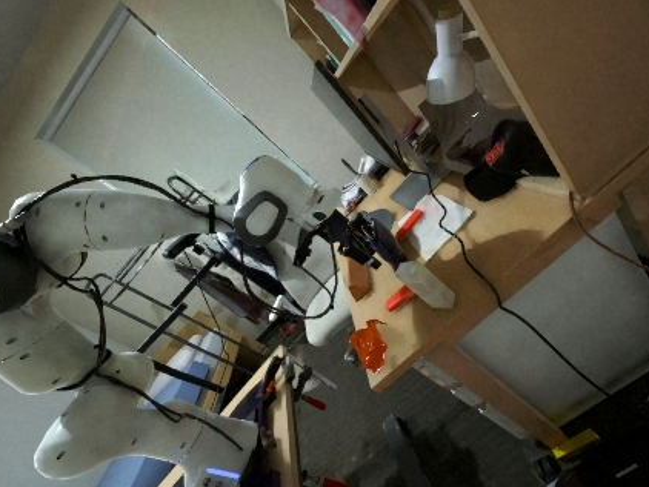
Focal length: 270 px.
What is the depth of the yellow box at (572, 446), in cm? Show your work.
Physical size: about 13.6 cm
Endpoints: (555, 455), (596, 435)
Size in the image = sqrt((596 - 555)^2 + (455 - 435)^2) = 46 px
Distance = focal length * physical size / size in the image = 270 * 13.6 / 46 = 79.8 cm
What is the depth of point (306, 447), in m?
1.679
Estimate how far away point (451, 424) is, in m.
1.152
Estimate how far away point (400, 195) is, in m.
1.070
